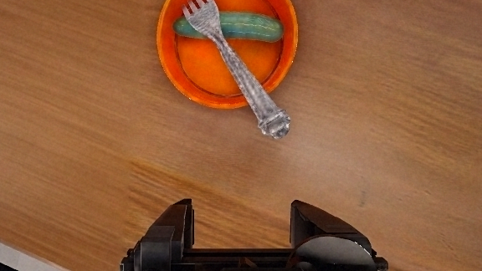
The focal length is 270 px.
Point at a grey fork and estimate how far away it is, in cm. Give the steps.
Location: (268, 117)
Edge pixels: (199, 8), (283, 136)
Size in the image = sqrt((283 - 199)^2 + (136 - 8)^2) = 153 px
Physical size ≈ 10.0 cm
Depth = focal length * physical size / size in the image = 270 * 10.0 / 153 = 17.6 cm
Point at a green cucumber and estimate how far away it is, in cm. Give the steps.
Location: (249, 22)
Edge pixels: (220, 23), (284, 28)
Size in the image = sqrt((284 - 220)^2 + (28 - 23)^2) = 64 px
Physical size ≈ 4.2 cm
Depth = focal length * physical size / size in the image = 270 * 4.2 / 64 = 17.7 cm
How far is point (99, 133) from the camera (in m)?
0.223
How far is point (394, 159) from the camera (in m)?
0.196
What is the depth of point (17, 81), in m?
0.226
